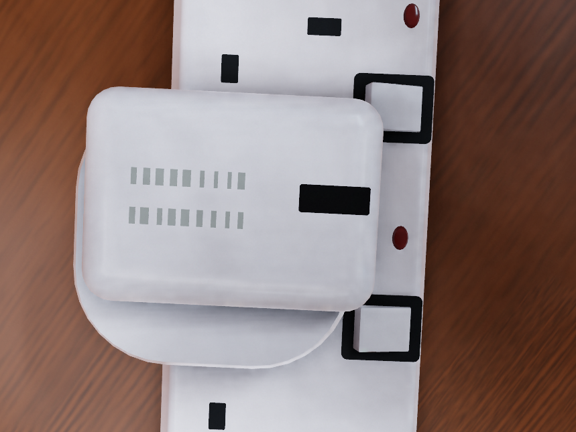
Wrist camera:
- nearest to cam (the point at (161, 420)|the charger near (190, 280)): the charger near (190, 280)
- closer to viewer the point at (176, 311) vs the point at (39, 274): the point at (176, 311)
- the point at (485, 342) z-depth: 171 millimetres
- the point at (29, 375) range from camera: 167 millimetres
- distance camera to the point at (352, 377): 141 millimetres
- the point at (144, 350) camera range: 114 millimetres
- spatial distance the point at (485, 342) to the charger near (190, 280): 107 millimetres
